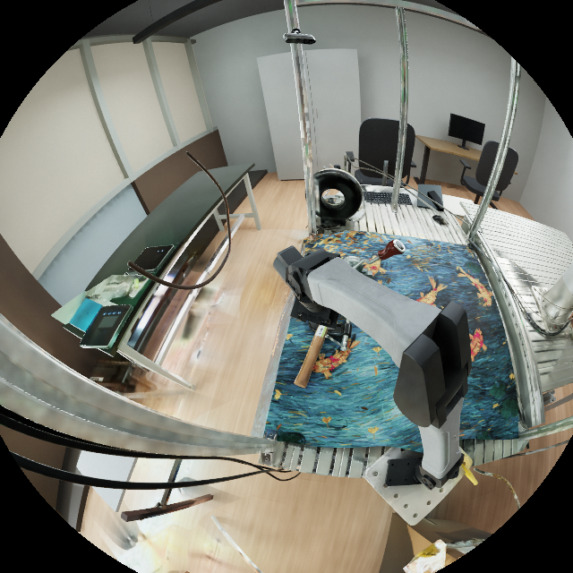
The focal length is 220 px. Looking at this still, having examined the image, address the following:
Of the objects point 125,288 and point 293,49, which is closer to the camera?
point 293,49

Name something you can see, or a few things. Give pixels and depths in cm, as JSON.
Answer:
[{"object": "hammer", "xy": [303, 374], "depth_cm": 53.0}, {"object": "metal clamp", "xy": [354, 263], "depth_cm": 70.0}, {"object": "flat black slab", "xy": [98, 337], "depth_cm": 70.5}]

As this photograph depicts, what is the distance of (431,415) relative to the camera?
0.169 metres

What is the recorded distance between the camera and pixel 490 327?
53.3 centimetres

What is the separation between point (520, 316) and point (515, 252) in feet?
1.313

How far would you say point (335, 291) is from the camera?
28.2 centimetres

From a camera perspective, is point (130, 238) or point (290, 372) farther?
point (130, 238)

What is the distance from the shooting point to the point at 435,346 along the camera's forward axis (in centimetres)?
16.5

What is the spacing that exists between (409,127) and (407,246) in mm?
1164

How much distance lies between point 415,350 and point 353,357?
0.440 metres

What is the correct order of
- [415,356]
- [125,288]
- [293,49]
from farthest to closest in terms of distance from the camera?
[125,288], [293,49], [415,356]

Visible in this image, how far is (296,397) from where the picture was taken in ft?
1.732

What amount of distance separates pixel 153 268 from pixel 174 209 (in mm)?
671

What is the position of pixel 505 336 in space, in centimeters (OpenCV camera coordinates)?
(76.8, 17.4, 49.4)

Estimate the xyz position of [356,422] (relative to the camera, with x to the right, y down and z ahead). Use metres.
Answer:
(0.175, 0.337, 0.462)

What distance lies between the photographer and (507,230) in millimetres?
735

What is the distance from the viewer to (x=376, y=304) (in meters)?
0.233

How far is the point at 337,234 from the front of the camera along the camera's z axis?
0.894 metres
